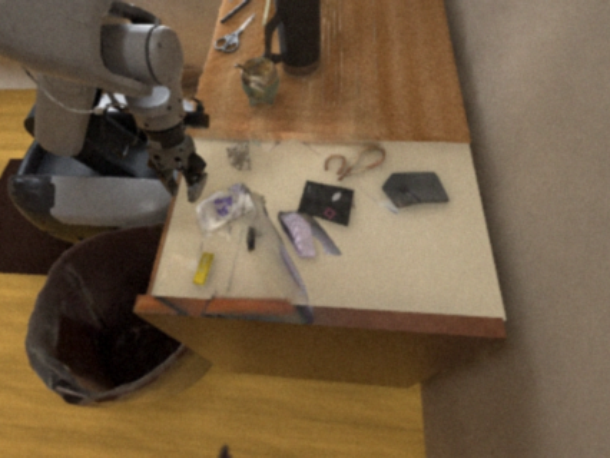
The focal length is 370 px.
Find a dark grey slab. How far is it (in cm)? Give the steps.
Pixel: (424, 186)
Edge pixels: (383, 191), (442, 185)
Span in the image = √((442 − 383)² + (191 − 185)²) = 59 px
Real span ≈ 10.8 cm
Distance from the camera = focal length × real span ÷ span in the image = 370 × 10.8 ÷ 59 = 67.7 cm
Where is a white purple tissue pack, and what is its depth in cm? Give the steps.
Pixel: (239, 205)
Edge pixels: (197, 221), (248, 194)
Span in the image = √((248 − 197)² + (221 − 194)²) = 58 px
Real span ≈ 11.2 cm
Distance from the camera = focal length × real span ÷ span in the image = 370 × 11.2 ÷ 58 = 71.4 cm
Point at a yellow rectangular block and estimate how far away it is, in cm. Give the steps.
Pixel: (208, 261)
Edge pixels: (198, 284), (209, 252)
Span in the image = √((209 − 198)² + (284 − 252)²) = 34 px
Real span ≈ 6.2 cm
Distance from the camera = focal length × real span ÷ span in the image = 370 × 6.2 ÷ 34 = 67.5 cm
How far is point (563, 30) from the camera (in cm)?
51.1
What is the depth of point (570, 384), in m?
0.469
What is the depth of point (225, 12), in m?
1.032
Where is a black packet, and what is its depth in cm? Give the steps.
Pixel: (327, 199)
Edge pixels: (302, 196), (350, 208)
Span in the image = √((350 − 302)² + (208 − 196)²) = 49 px
Real span ≈ 9.6 cm
Distance from the camera = focal length × real span ÷ span in the image = 370 × 9.6 ÷ 49 = 72.5 cm
